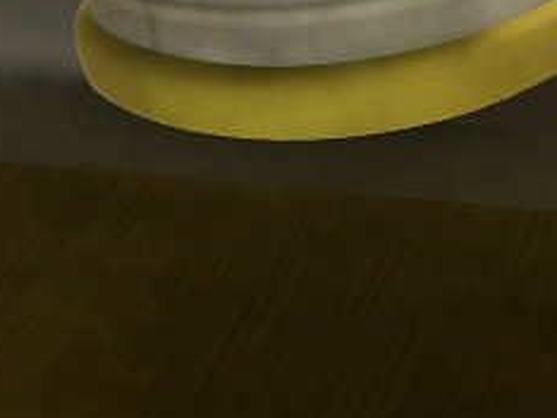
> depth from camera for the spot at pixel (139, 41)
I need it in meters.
0.347 metres.
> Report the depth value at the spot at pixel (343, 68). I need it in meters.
0.336 metres.
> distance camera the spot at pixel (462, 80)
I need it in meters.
0.344 metres.
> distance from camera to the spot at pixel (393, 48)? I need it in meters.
0.340 metres.
